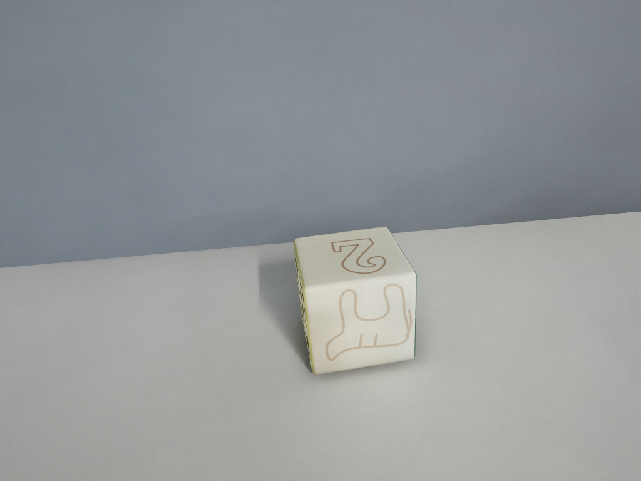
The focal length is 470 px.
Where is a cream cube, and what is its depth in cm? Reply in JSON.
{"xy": [362, 269], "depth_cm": 12.8}
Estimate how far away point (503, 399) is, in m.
0.124
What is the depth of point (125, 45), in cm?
17.1
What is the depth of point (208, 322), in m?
0.163
